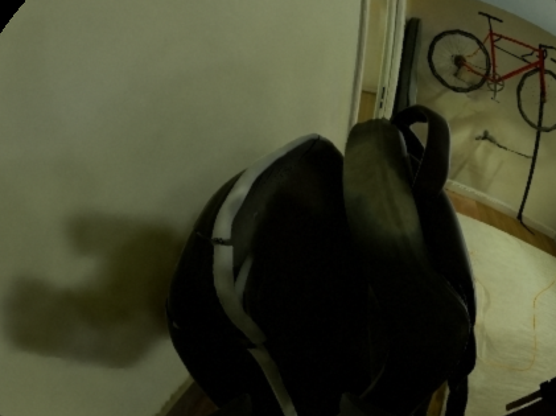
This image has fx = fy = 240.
**Want to know: the black backpack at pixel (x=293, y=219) or the spot at pixel (x=414, y=138), nearer the gripper tips?
A) the spot at pixel (x=414, y=138) B) the black backpack**
A

**Want to know: the spot at pixel (x=263, y=177) or the spot at pixel (x=124, y=73), nearer the gripper tips?
A) the spot at pixel (x=124, y=73) B) the spot at pixel (x=263, y=177)**
B

